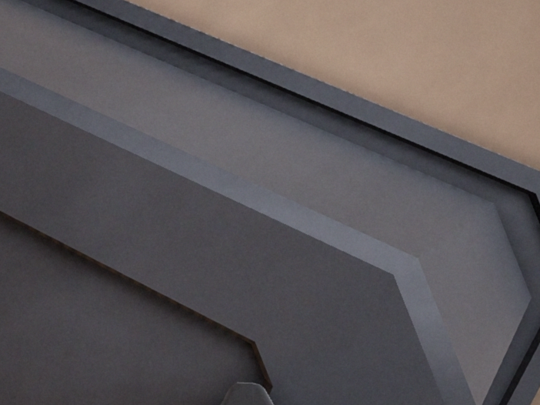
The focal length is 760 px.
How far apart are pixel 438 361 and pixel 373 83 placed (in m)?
0.070

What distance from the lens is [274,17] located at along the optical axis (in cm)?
16.1

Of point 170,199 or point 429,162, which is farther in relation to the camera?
point 429,162

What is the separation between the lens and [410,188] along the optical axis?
13.8cm

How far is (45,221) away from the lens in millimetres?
119

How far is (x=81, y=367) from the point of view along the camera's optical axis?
12.4 centimetres

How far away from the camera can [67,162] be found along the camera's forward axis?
117mm

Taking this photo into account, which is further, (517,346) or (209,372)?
(517,346)

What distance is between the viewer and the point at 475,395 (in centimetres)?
10.6

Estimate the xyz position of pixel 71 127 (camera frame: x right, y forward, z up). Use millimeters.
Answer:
(-30, 115, 11)

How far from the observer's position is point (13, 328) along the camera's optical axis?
0.418 ft

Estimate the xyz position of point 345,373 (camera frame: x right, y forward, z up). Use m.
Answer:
(0.011, 0.108, -0.024)

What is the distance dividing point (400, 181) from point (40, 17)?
86 millimetres

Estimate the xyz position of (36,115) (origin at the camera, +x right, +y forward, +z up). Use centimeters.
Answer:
(-3.6, 11.7, 1.4)

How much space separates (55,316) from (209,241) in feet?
0.107

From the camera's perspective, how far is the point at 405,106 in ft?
0.510

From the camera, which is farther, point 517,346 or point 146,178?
point 517,346

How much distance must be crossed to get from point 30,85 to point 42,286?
33 mm

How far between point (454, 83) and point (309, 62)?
1.17 inches

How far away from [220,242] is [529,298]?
70 millimetres

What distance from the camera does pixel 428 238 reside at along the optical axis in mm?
115
